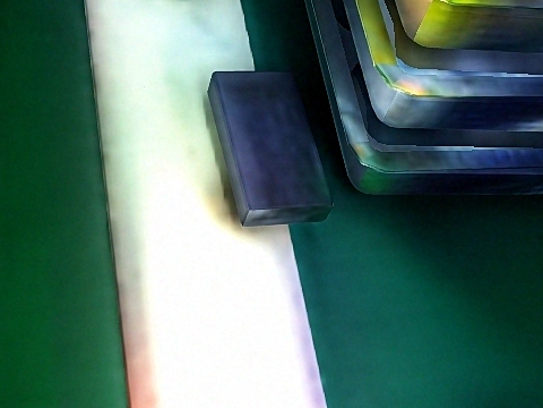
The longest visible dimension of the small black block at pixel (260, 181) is 1.8 in.
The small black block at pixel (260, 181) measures 1.0 in across.
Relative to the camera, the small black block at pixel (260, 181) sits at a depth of 8.7 in.
